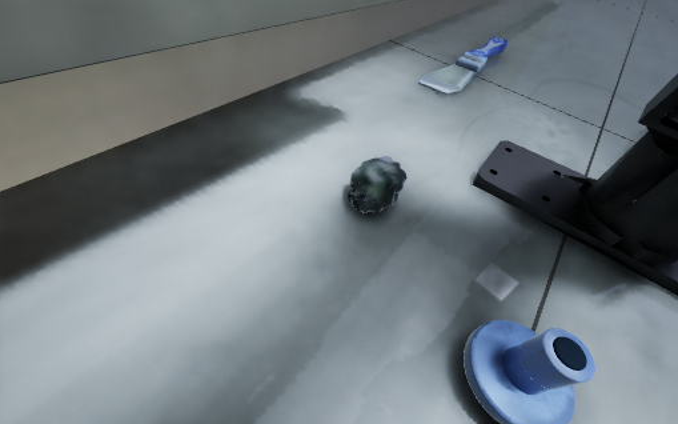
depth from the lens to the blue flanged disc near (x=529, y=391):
0.114 m
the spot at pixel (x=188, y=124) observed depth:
0.232 m
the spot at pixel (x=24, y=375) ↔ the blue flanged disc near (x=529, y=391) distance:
0.203 m
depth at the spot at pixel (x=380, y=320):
0.148 m
